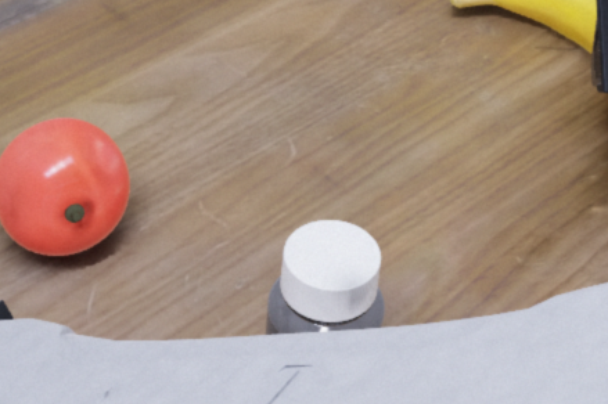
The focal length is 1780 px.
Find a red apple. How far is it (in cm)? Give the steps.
Location: (38, 184)
Opposite edges: (61, 117), (61, 255)
Apparent size = 255 - 117 = 138 px
Real size ≈ 5.8 cm
Depth = focal length * real size / apparent size = 1780 * 5.8 / 138 = 74.8 cm
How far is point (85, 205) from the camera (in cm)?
73.9
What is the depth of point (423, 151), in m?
0.848
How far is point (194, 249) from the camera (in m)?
0.780
